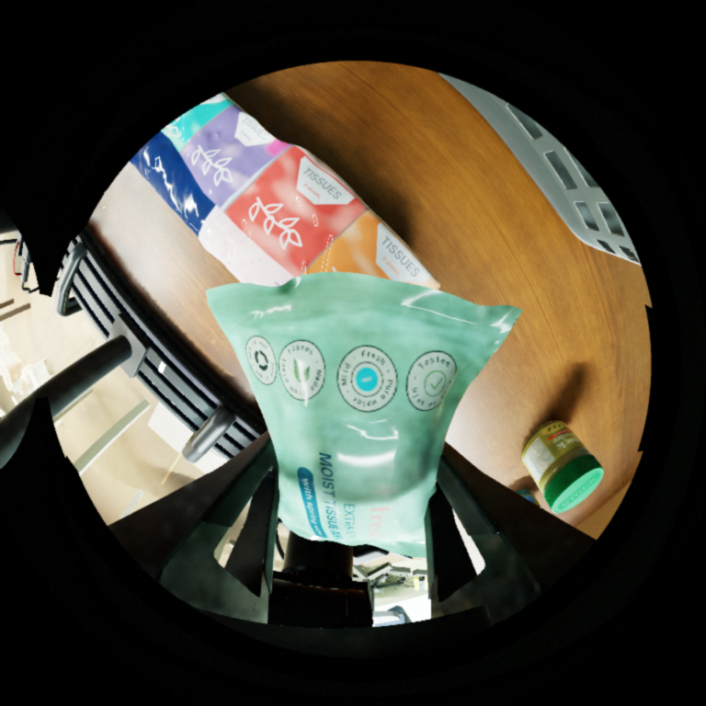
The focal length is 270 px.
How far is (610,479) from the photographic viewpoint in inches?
11.62

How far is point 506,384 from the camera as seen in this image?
212mm

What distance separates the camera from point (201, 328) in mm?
196

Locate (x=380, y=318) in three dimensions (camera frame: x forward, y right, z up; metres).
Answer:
(0.060, 0.006, 0.008)

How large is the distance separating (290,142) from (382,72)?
0.300 ft

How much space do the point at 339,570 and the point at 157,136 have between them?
12.83 inches

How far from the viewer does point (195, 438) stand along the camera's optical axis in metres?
0.197

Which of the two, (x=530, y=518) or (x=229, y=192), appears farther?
(x=229, y=192)

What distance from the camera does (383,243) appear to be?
11.7cm

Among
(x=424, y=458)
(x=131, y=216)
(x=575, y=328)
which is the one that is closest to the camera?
(x=424, y=458)

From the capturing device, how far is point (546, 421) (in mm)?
230

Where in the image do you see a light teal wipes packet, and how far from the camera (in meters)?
(393, 356), 0.057 meters

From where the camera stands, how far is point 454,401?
67 millimetres

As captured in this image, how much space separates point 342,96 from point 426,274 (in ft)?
0.492

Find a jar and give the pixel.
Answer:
[546,460]

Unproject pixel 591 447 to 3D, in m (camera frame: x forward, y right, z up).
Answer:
(0.252, 0.339, -0.134)

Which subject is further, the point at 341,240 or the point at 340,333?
the point at 341,240

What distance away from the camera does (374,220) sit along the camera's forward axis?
113mm

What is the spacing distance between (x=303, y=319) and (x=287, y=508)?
0.234 feet
